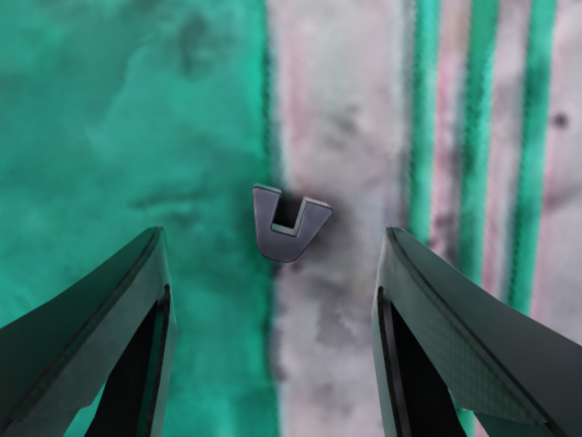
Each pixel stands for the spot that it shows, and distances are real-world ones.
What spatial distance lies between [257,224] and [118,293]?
1.71 inches

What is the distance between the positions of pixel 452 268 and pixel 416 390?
2.4cm

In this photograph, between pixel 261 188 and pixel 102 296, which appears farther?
pixel 261 188

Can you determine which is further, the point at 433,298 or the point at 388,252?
the point at 388,252

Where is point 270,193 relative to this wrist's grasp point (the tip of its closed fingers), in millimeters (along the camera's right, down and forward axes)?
(0, -13, 4)

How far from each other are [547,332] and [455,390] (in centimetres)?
1.3

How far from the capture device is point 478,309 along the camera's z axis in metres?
0.071

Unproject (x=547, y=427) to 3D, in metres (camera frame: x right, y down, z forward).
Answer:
(0.023, 0.019, 0.049)

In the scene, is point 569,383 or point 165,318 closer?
point 569,383

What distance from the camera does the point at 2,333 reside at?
6.1 cm

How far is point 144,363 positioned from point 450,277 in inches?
2.17

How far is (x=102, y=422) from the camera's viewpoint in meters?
0.088

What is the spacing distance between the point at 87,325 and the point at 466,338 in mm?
46

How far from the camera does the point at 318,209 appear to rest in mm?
112

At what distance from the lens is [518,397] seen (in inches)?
2.04

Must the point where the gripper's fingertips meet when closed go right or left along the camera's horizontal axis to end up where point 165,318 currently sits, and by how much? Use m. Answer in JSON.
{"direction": "left", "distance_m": 0.020}

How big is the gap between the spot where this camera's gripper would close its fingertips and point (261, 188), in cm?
1.4

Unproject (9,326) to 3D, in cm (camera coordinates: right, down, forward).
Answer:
(-3.5, 1.3, 6.3)

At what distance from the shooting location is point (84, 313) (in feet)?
0.219

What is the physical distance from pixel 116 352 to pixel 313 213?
0.175 feet

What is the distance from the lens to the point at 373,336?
10.5 centimetres

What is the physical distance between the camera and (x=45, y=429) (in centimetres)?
5.4

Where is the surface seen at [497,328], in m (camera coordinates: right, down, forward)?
(0.025, 0.014, 0.066)

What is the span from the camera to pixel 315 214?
4.39 inches
